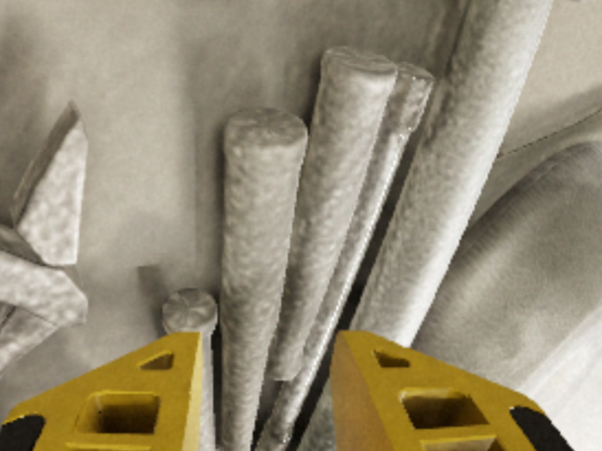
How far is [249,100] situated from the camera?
0.152 metres

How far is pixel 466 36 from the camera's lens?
16.0cm

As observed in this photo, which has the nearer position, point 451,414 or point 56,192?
point 451,414

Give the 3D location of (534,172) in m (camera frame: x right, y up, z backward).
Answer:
(0.098, 0.022, -0.251)

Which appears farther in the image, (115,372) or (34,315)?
(34,315)

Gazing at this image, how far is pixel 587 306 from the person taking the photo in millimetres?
257

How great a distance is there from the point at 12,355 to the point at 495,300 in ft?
0.595

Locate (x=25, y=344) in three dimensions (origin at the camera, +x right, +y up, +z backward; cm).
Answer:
(-6.2, -2.7, -13.0)

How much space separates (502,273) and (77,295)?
0.169 meters

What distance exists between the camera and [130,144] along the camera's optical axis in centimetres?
13.8

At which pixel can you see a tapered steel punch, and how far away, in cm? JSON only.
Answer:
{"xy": [255, 238], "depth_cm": 15.5}

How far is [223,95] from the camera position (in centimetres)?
14.6

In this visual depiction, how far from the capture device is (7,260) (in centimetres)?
11.6

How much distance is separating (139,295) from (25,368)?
0.125 feet

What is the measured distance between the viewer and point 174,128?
0.143m

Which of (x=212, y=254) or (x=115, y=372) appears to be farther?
(x=212, y=254)

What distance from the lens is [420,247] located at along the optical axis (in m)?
0.191

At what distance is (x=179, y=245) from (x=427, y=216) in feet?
0.242
